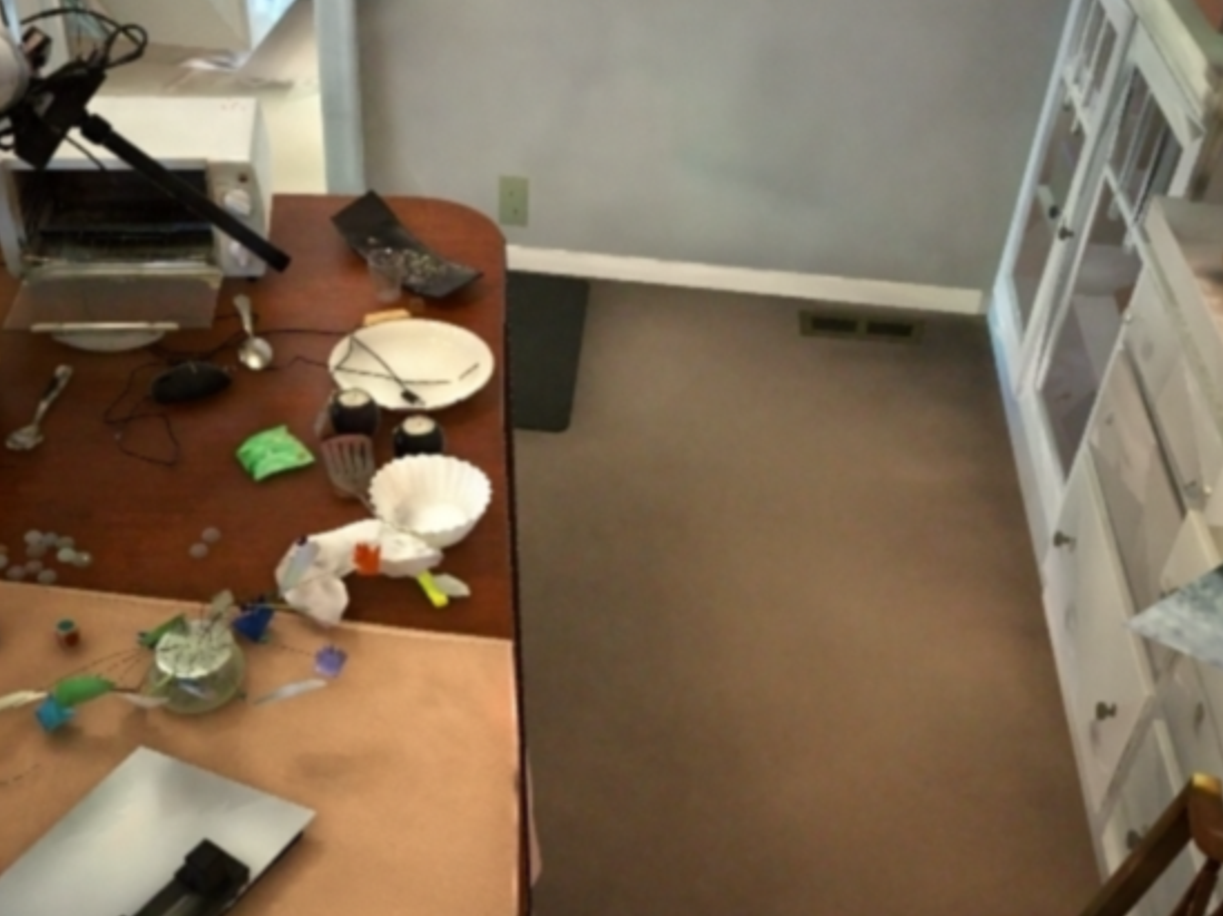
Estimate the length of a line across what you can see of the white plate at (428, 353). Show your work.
Physical size ~ 21.7 cm
Edge pixels: (329, 365), (492, 365)
Size in pixels = 492 - 329 = 163 px
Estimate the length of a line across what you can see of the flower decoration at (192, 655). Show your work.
Physical size ~ 9.7 cm
Edge pixels: (171, 619), (220, 704)
Size in pixels = sqrt((220 - 171)**2 + (704 - 619)**2) = 98 px
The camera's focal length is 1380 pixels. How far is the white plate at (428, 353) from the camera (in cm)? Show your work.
Distance from the camera = focal length * physical size / size in pixels = 1380 * 21.7 / 163 = 183.7 cm
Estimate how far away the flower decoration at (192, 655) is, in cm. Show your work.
Distance from the camera = focal length * physical size / size in pixels = 1380 * 9.7 / 98 = 136.6 cm
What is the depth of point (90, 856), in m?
1.221
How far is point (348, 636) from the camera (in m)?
1.493
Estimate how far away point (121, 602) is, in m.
1.514
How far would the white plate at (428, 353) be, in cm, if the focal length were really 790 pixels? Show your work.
Distance from the camera = focal length * physical size / size in pixels = 790 * 21.7 / 163 = 105.2 cm
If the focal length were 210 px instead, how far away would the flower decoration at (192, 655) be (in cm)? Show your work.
Distance from the camera = focal length * physical size / size in pixels = 210 * 9.7 / 98 = 20.8 cm
